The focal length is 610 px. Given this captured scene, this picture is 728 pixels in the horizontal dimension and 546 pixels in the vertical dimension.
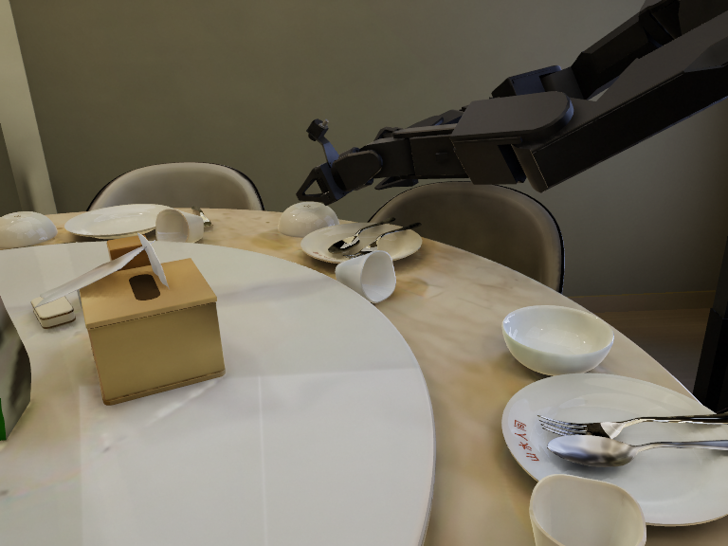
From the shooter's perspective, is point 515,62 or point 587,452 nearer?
point 587,452

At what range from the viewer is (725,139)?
225.7cm

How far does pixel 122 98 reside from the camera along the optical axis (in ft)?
6.947

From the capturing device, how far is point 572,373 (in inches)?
24.59

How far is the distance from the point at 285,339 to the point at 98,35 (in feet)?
5.862

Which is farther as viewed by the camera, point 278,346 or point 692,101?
point 692,101

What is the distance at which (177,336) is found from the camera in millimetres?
596

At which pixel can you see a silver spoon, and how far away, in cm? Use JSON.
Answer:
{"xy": [594, 445], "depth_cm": 53.3}

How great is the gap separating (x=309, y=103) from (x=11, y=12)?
3.311 feet

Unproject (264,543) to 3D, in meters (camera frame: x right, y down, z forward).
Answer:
(-0.070, 0.191, 0.430)

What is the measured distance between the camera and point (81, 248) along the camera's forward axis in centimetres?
100.5

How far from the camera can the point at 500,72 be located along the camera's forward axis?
2134 millimetres

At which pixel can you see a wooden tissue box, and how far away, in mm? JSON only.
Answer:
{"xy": [156, 364], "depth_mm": 597}

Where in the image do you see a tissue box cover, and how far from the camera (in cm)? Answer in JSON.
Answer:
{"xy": [138, 290], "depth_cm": 61.6}

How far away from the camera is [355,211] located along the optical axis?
230.7 cm

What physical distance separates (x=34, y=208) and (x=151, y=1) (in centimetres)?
86.9

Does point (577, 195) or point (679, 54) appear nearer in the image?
point (679, 54)

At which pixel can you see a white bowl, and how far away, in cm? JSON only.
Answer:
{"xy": [573, 352], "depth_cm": 69.7}

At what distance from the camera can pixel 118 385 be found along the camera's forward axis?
0.587m

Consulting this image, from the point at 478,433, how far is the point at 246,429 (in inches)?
8.48

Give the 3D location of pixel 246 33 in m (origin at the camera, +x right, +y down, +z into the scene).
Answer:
(-0.395, -0.808, 2.054)
